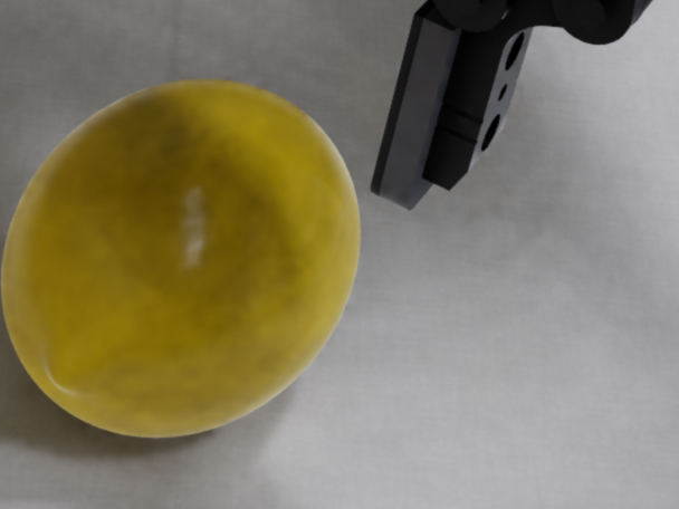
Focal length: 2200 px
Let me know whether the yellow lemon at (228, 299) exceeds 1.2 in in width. Yes.
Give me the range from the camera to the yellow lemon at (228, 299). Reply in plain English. In camera coordinates, the yellow lemon at (228, 299) has a depth of 15.0 in.
